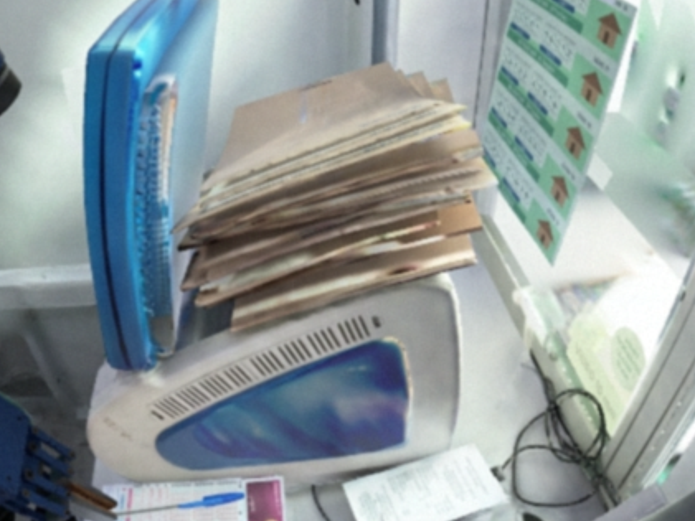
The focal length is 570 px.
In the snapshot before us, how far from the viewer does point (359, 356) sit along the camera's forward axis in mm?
483

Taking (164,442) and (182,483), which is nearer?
(164,442)

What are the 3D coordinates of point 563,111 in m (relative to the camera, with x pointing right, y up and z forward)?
(0.249, 0.172, 0.611)

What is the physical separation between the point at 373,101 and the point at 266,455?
39.1 cm

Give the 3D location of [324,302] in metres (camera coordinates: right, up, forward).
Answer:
(-0.018, -0.033, 0.442)

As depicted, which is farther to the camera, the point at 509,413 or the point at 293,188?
the point at 509,413

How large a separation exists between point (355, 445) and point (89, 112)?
1.326ft

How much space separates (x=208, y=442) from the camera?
53.3 cm

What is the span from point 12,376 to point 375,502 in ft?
4.766

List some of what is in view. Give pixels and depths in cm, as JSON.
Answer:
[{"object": "white paper slip", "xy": [459, 478], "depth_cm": 58.1}, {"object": "hanging green lottery tickets", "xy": [557, 55], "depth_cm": 61.1}, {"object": "brown envelopes", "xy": [410, 149], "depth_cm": 48.6}]

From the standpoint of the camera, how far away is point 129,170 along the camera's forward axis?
358 millimetres

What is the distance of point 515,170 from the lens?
747 millimetres

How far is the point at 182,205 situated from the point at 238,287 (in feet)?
0.363

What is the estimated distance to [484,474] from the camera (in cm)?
58.3

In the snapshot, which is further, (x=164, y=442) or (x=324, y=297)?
(x=164, y=442)

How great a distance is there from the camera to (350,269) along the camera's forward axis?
18.17 inches

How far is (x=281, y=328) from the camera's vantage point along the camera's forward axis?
17.92 inches

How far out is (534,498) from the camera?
61.3cm
